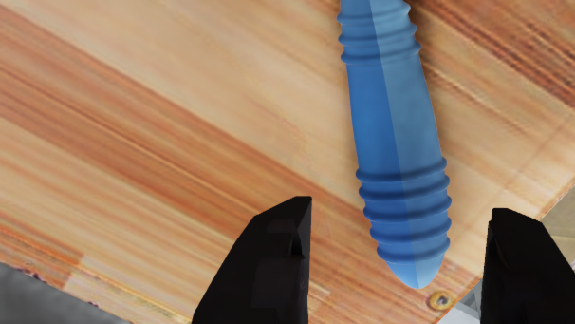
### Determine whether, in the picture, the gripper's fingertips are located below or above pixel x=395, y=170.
Below.

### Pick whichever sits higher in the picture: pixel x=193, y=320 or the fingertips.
The fingertips.

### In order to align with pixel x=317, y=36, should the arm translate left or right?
Left.

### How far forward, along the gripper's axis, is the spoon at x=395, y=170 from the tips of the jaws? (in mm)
36mm.

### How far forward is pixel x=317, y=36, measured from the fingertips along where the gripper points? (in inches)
1.8in.

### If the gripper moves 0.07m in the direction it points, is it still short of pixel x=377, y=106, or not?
No.

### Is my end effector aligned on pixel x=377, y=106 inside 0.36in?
No.

